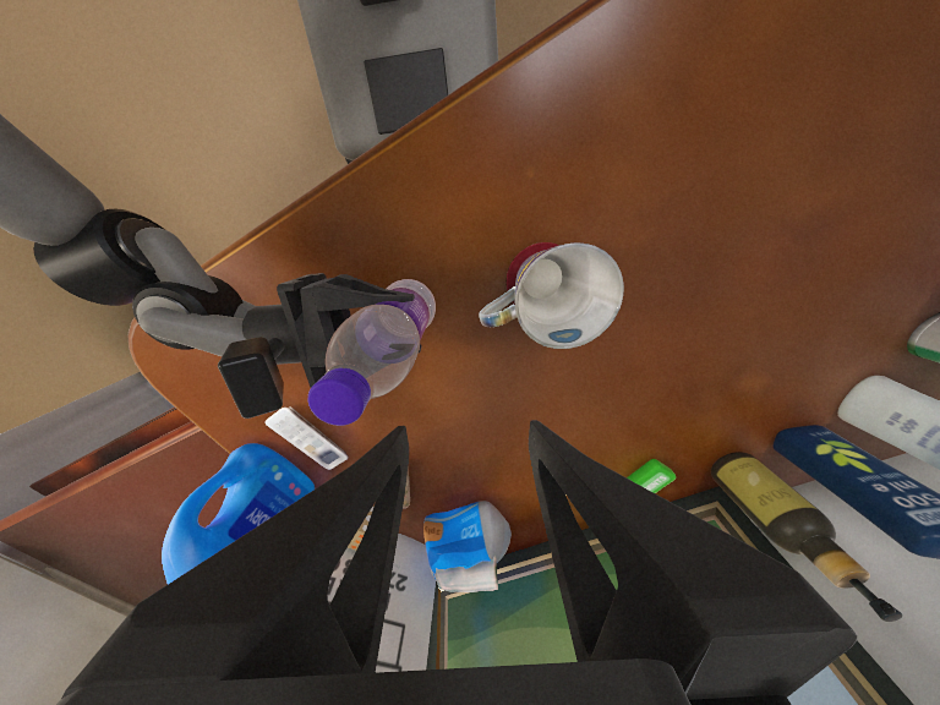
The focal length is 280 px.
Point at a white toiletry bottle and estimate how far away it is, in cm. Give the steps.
Pixel: (873, 402)
Endpoints: (887, 442), (914, 390)
Size in the image = sqrt((914 - 887)^2 + (442 - 390)^2) = 59 px
Actual size: about 7.4 cm
Depth = focal length * actual size / size in the image = 280 * 7.4 / 59 = 35.1 cm
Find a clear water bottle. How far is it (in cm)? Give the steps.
Pixel: (388, 337)
Endpoints: (352, 315), (417, 355)
Size in the image = sqrt((417 - 352)^2 + (355 - 315)^2) = 76 px
Actual size: about 5.5 cm
Depth = focal length * actual size / size in the image = 280 * 5.5 / 76 = 20.3 cm
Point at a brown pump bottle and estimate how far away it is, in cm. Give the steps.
Pixel: (776, 506)
Endpoints: (760, 528), (793, 488)
Size in the image = sqrt((793 - 760)^2 + (528 - 488)^2) = 52 px
Actual size: about 7.4 cm
Depth = focal length * actual size / size in the image = 280 * 7.4 / 52 = 39.8 cm
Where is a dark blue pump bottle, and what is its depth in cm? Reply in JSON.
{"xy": [872, 498], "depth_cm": 33.8}
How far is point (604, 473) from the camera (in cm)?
6.8
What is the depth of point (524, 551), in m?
0.568
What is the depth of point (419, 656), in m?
0.434
